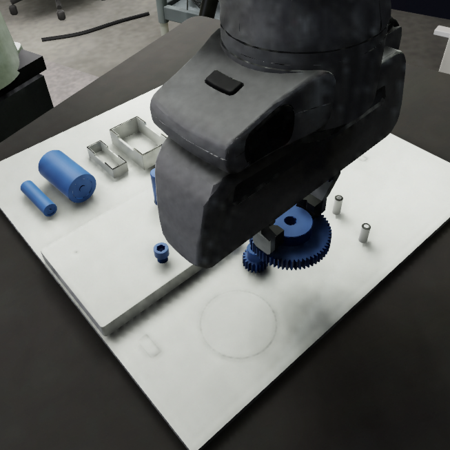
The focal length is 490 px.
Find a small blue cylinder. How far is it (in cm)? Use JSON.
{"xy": [49, 209], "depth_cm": 47.9}
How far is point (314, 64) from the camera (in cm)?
23.0
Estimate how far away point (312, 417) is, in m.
0.338
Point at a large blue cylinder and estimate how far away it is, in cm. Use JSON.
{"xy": [56, 174], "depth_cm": 48.7}
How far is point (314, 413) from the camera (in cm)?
34.0
